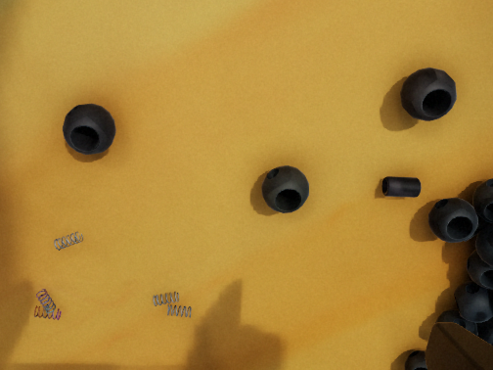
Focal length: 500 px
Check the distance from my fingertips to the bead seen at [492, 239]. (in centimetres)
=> 13.9cm
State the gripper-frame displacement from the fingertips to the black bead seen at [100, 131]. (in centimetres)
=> 3.9cm to the left; 0.7cm up; 8.2cm forward
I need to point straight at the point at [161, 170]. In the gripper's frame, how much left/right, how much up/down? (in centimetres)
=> 2.2cm to the left; 1.8cm down
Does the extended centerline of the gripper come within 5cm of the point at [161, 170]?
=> yes
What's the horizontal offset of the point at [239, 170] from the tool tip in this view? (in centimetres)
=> 0.8cm to the right
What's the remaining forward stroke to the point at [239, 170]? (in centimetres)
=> 10.0cm
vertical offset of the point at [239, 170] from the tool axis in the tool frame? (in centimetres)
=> 1.8cm down
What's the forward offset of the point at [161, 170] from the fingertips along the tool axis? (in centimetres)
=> 9.9cm
